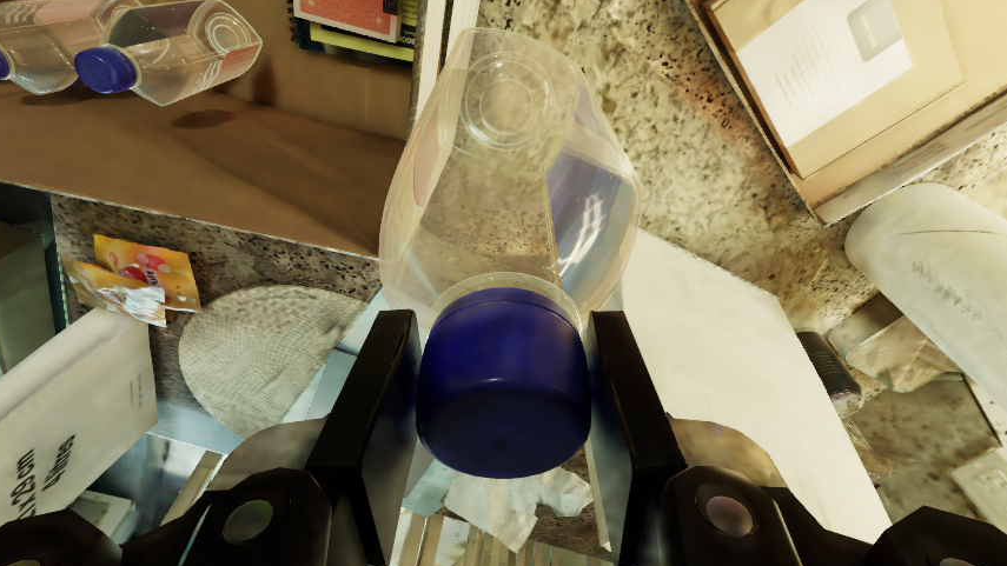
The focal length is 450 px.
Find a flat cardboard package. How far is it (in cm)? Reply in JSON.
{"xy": [850, 55], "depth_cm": 44.1}
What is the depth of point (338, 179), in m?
0.406
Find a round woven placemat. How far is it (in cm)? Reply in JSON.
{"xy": [243, 330], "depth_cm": 55.9}
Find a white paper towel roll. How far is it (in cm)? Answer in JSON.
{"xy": [916, 238], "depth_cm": 49.4}
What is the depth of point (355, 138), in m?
0.498
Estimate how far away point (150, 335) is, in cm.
57.6
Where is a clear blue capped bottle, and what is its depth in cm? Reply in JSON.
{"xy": [468, 218], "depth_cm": 8.9}
